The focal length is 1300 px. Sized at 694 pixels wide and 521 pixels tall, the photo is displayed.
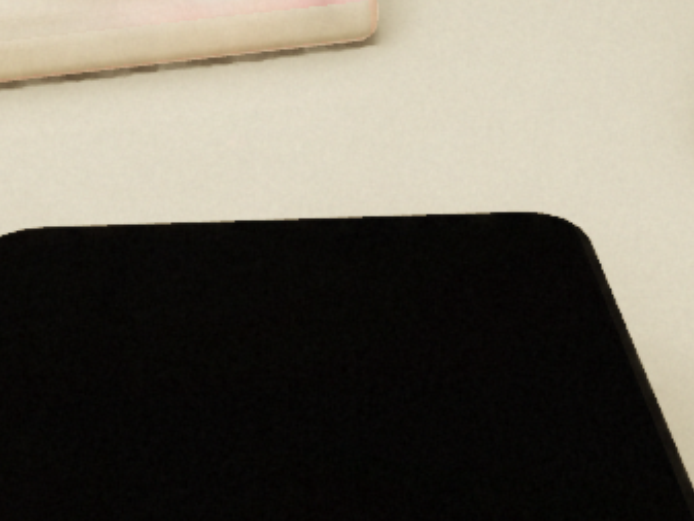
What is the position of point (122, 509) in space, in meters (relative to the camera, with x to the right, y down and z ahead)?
(-0.023, 0.026, 0.134)

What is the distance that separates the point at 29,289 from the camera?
17.3cm

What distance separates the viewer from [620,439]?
0.466ft

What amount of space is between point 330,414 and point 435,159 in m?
0.12

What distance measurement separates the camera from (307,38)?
291mm

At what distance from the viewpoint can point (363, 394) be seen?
0.495 feet

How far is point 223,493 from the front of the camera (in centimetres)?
13.6

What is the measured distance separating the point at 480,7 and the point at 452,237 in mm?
136

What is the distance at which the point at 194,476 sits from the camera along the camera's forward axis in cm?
13.8

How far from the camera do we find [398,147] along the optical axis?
0.868 feet

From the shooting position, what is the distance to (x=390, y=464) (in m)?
0.14

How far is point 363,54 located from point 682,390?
120 mm

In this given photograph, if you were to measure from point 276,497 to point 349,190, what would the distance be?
0.412ft

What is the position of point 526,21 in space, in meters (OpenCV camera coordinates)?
(0.041, -0.055, 0.301)

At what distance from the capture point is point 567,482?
136 millimetres

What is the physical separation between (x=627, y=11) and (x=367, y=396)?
179mm

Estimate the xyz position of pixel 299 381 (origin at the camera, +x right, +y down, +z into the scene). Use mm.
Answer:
(-6, 14, 153)
